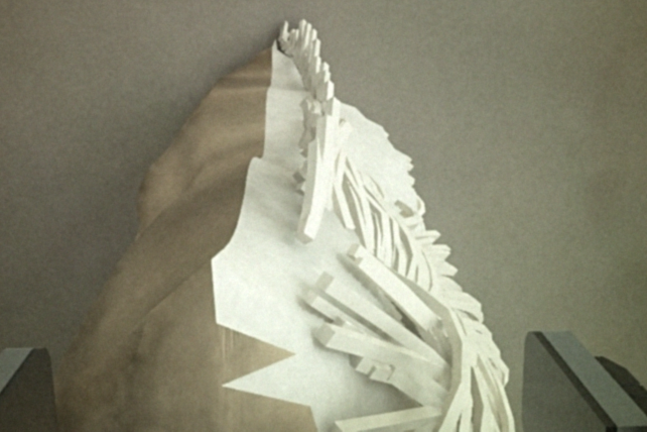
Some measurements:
Prompt: How far is the surface at (54,345) laterally from where the fingertips are?
1. right: 6 inches
2. left: 6 inches
Response: 2. left: 6 inches

Prompt: Find the left/right offset of the surface at (32,109) relative to the tips of the gripper.
1. left: 6 inches
2. right: 6 inches
Response: 1. left: 6 inches

Prompt: What left-right and up-down translation of the end effector aligns it with the surface at (428,107), leaving depth alone?
1. left: 4 inches, up: 0 inches
2. right: 4 inches, up: 0 inches
Response: 2. right: 4 inches, up: 0 inches

Prompt: From the camera, how far is the surface at (428,107)?
1. 22 inches
2. 12 inches
Response: 1. 22 inches

